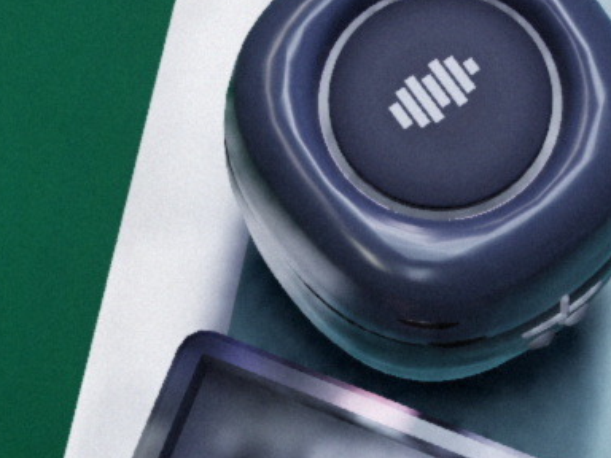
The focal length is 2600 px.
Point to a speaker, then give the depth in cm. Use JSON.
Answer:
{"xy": [438, 96], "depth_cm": 69.7}

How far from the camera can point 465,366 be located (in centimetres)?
75.4

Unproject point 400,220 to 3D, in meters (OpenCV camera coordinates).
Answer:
(0.025, -0.002, 0.688)

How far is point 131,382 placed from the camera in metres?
0.823

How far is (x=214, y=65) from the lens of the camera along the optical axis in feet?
2.772

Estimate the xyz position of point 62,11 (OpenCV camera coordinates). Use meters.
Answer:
(-0.080, -0.072, 0.854)

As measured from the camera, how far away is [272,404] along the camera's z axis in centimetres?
71.1

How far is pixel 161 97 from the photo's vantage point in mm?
843

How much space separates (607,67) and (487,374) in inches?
6.15

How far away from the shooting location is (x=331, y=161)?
2.282ft

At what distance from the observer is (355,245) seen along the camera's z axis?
2.252 ft

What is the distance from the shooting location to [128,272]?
83.1cm
